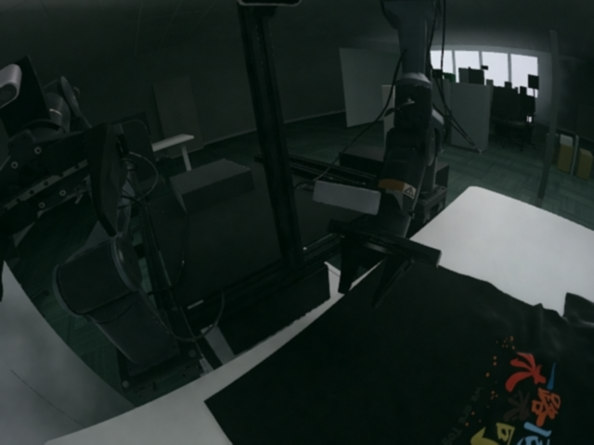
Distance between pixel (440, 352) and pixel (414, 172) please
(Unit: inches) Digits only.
9.5
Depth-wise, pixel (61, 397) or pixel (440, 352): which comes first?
pixel (440, 352)
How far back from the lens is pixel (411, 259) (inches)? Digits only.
11.5
